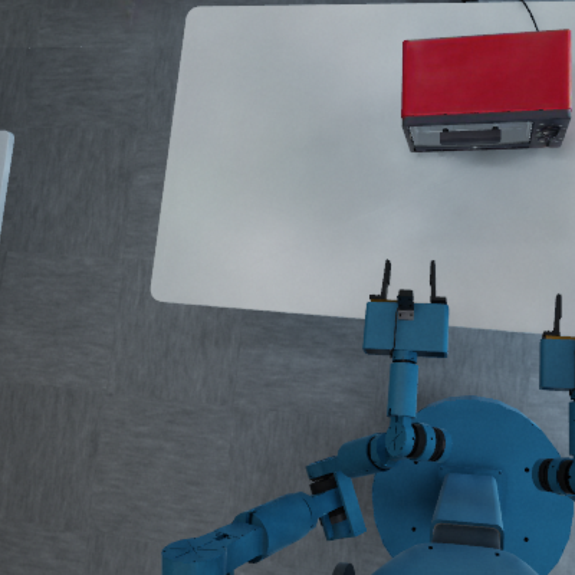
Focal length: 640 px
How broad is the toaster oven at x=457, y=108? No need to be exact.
About 1 foot across.
